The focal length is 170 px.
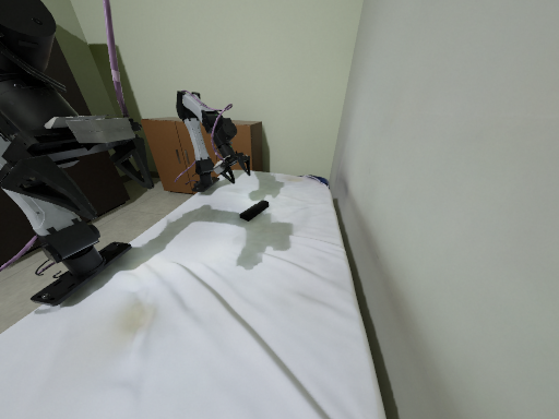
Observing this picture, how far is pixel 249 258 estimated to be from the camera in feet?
1.90

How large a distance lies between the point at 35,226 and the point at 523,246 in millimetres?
855

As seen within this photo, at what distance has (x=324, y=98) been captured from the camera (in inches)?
67.40

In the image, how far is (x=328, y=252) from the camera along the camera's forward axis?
2.000ft

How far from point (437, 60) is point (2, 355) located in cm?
115.3

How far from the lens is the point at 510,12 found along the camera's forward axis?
0.28 m

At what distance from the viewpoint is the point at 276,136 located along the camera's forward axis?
1.96m

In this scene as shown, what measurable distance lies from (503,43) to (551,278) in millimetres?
373

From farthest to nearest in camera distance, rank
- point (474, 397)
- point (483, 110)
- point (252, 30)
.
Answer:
point (252, 30), point (483, 110), point (474, 397)

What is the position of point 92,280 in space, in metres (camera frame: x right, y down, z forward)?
(-0.518, 0.198, 0.479)

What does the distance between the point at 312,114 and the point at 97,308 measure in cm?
200.4

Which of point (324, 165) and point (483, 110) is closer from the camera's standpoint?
point (483, 110)

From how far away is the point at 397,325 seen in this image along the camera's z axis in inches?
19.03

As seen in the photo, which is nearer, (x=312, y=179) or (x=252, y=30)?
(x=312, y=179)

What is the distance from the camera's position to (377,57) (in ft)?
2.94

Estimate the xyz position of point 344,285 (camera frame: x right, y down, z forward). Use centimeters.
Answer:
(18.6, 21.7, 49.6)

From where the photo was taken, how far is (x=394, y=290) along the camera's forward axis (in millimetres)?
517

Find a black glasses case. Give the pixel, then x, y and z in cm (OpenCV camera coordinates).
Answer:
[251,214], at (-12.3, 2.2, 76.7)
